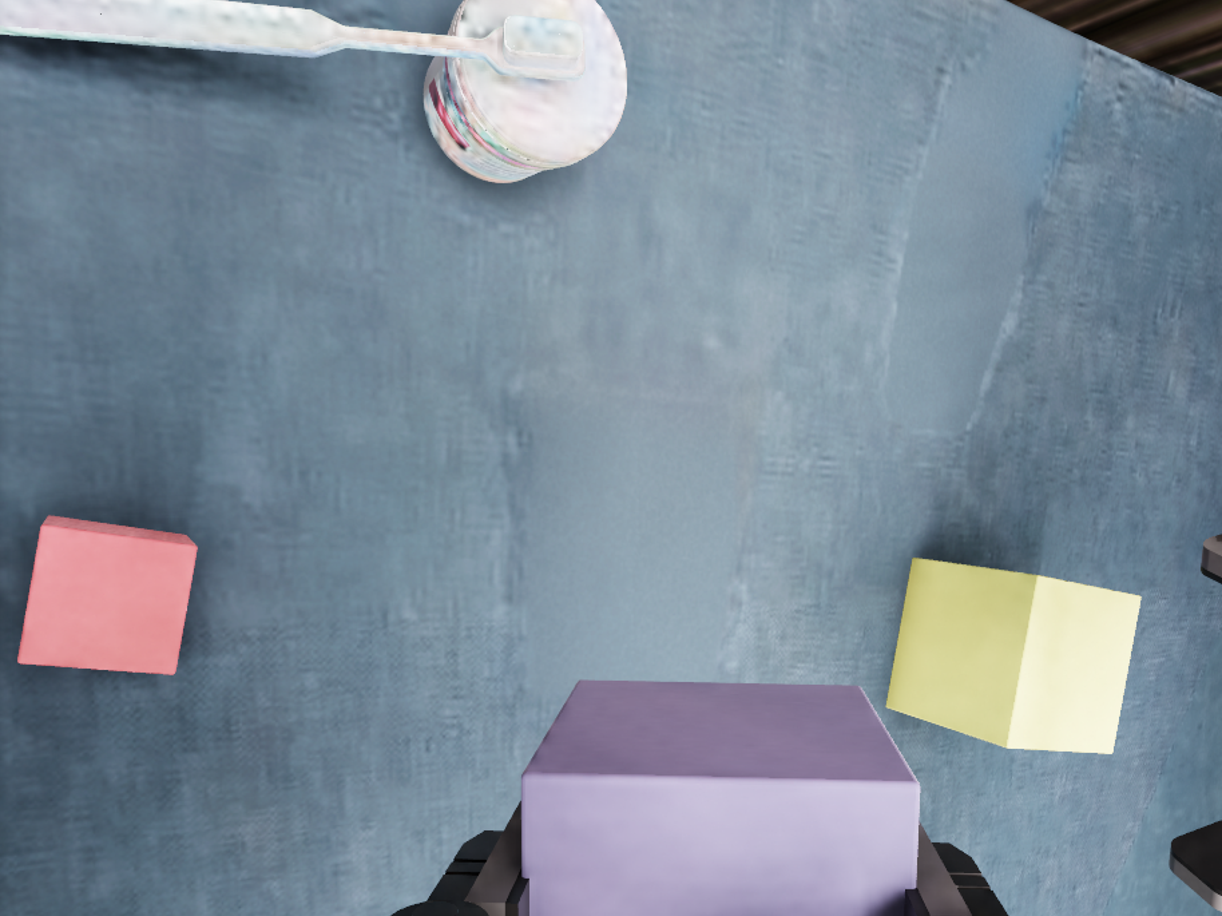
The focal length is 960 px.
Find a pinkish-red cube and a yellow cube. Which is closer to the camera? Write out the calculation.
Pinkish-red cube: at (99, 603), depth ≈ 24.6 cm
Yellow cube: at (1066, 694), depth ≈ 39.7 cm
Comparison: 24.6 < 39.7
Answer: pinkish-red cube
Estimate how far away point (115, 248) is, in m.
0.269
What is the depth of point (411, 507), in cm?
31.9
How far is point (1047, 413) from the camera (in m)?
0.478
